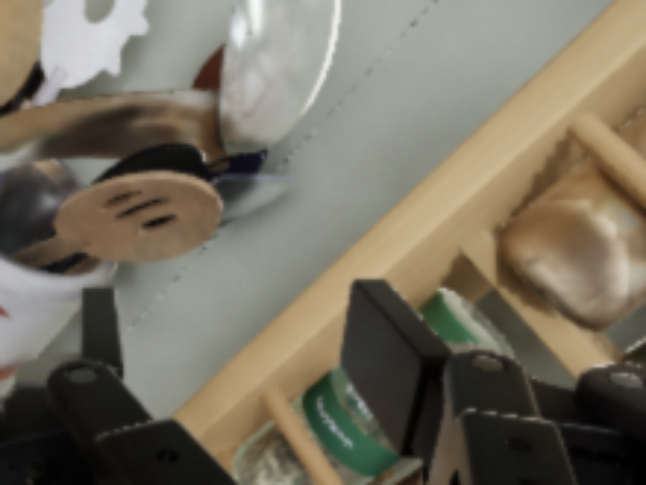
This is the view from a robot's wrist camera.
distance the slotted wooden spoon at (80, 227) to the surface at (535, 445) = 26 centimetres
distance the surface at (556, 330) to the surface at (157, 183) = 14 centimetres
distance the surface at (600, 310) to the surface at (303, 345) = 9 centimetres
distance the surface at (541, 236) to the surface at (612, 268) = 2 centimetres
measured depth of the slotted wooden spoon at (80, 227) = 33 centimetres
the surface at (535, 445) z-depth = 11 centimetres
the surface at (541, 236) z distance from camera = 26 centimetres
